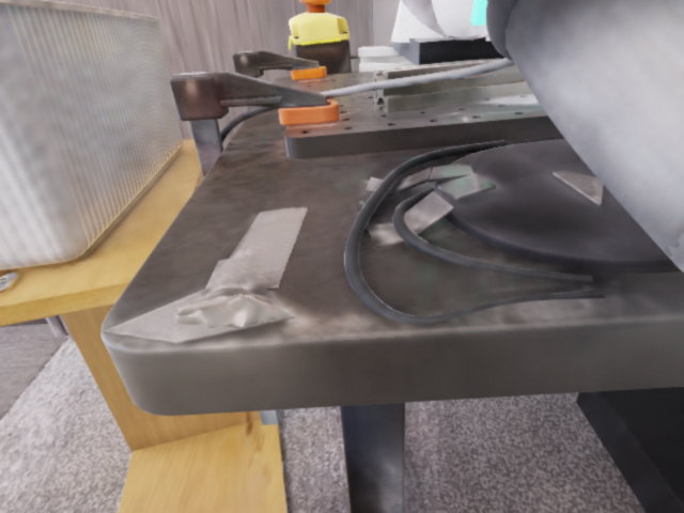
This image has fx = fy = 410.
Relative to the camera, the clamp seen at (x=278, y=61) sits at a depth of 45 cm.
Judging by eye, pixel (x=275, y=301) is 12 cm from the camera.
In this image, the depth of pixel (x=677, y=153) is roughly 8 cm.
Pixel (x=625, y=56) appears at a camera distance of 9 cm.
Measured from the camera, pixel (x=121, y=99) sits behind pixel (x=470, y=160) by 19 cm.
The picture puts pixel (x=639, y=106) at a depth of 8 cm.
